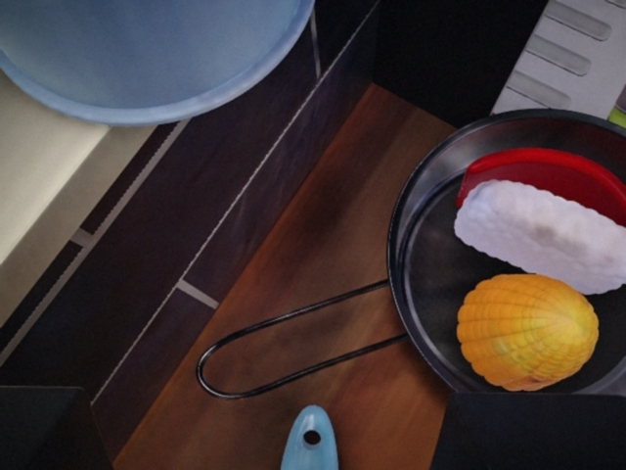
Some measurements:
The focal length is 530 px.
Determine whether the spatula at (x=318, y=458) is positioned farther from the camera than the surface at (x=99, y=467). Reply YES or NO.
YES.
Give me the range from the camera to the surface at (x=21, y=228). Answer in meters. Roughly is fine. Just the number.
0.07
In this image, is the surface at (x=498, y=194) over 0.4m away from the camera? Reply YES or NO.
NO.
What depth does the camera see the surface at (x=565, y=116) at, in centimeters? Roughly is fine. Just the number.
16
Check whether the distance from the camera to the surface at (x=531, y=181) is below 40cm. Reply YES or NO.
YES.
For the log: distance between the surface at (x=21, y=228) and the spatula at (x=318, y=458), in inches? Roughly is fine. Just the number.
4
